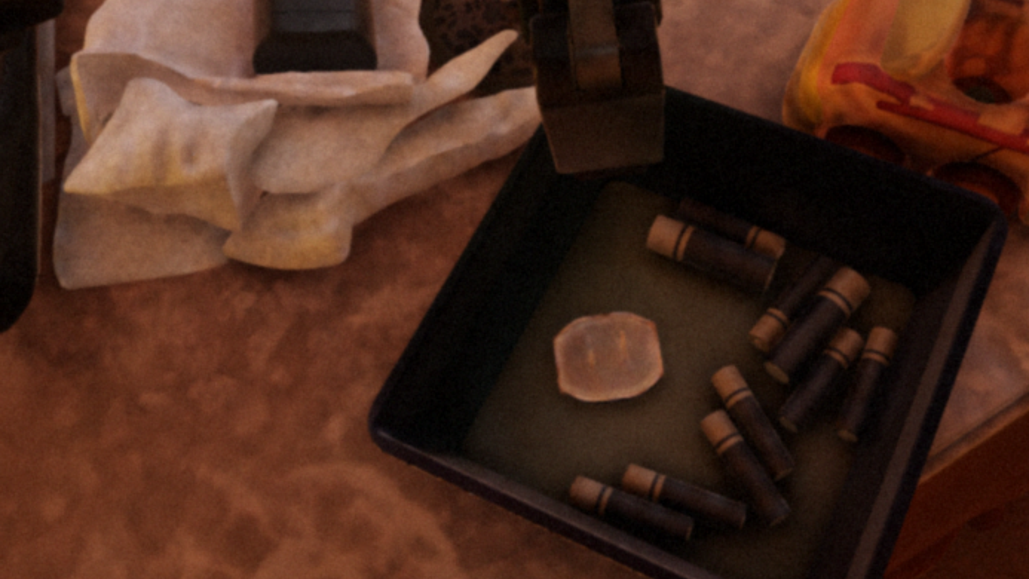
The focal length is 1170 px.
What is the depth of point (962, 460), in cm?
50.8
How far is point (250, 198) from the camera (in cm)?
47.6
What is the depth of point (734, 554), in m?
0.41
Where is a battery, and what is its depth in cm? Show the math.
Position in the image: (758, 275)
Edges: (650, 230), (772, 276)
Size in the image = √((772 - 650)² + (276 - 230)²) = 130 px
Real size ≈ 5.0 cm
Depth = focal length · real size / size in the image = 1170 · 5.0 / 130 = 45.0 cm
